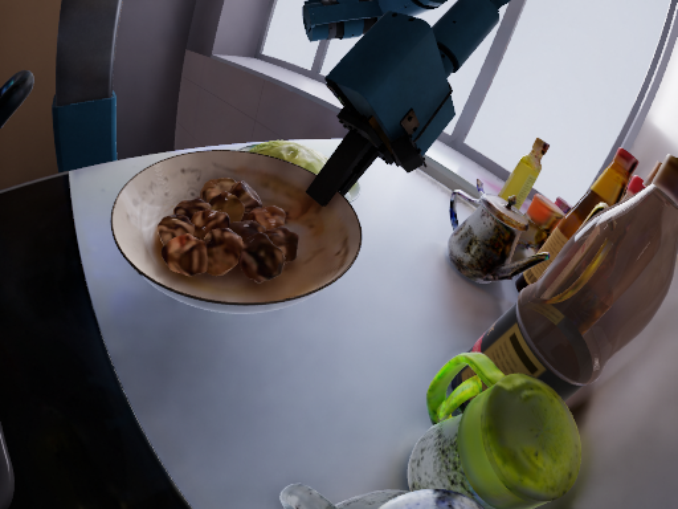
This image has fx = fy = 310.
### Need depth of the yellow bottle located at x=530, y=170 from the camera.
~45.3 cm

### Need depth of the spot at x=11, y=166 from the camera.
~94.4 cm

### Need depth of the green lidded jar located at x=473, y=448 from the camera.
~12.6 cm

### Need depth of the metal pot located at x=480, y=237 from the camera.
~37.9 cm

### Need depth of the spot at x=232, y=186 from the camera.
~24.9 cm

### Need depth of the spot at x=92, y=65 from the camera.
~37.0 cm

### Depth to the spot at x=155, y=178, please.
~22.3 cm

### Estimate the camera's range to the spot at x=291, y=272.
~22.7 cm

